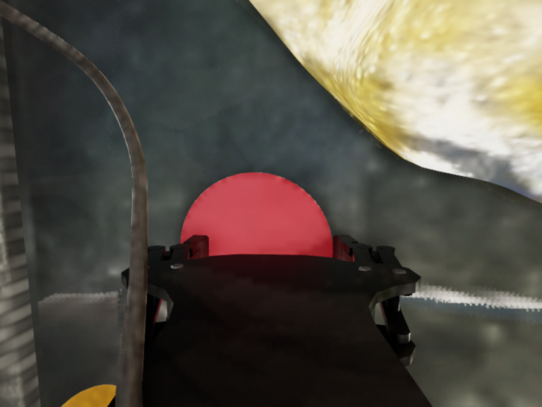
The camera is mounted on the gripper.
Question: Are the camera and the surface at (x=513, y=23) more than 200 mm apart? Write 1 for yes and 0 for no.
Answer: 0

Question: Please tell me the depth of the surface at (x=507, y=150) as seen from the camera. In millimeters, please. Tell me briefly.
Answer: 133 mm.

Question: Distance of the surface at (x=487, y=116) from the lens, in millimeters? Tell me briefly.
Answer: Approximately 124 mm.

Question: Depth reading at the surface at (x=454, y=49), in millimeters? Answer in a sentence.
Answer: I'd say 120 mm.

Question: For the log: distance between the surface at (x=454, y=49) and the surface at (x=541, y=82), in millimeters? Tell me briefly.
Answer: About 42 mm apart.

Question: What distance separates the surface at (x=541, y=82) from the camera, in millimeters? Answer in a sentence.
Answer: The surface at (x=541, y=82) sits about 121 mm away.

